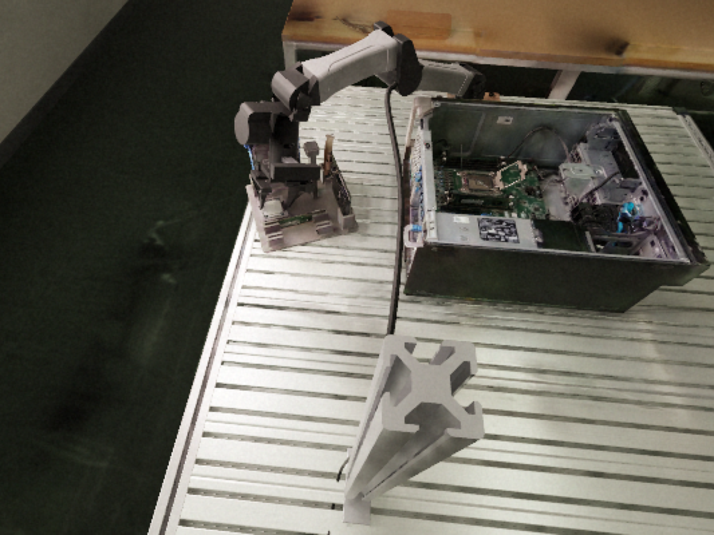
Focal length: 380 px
Tell me the distance from the viewpoint to the open computer case at [553, 260]. Use mm. Answer in JSON.
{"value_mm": 650}
Tell me the distance from the viewpoint to the brown rectangular panel at [436, 22]. Use mm. Answer in JSON.
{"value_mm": 1591}
Tell me the distance from the viewpoint to pixel [572, 198]. Use mm. Answer in JSON.
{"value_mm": 909}
Tell me the distance from the viewpoint to pixel [640, 68]. Use mm. Answer in JSON.
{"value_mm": 1540}
Tell me the distance from the viewpoint to pixel [481, 119]. Use mm. Answer in JSON.
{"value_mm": 899}
Tell me the distance from the viewpoint to pixel [231, 220]. Use mm. Answer in JSON.
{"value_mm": 1928}
Which one's nearer, pixel [272, 349] or pixel [194, 201]? Answer in JSON.
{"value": "pixel [272, 349]"}
Checking: how far is pixel [312, 226] from my camera right now, in mm? Answer in JSON.
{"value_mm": 855}
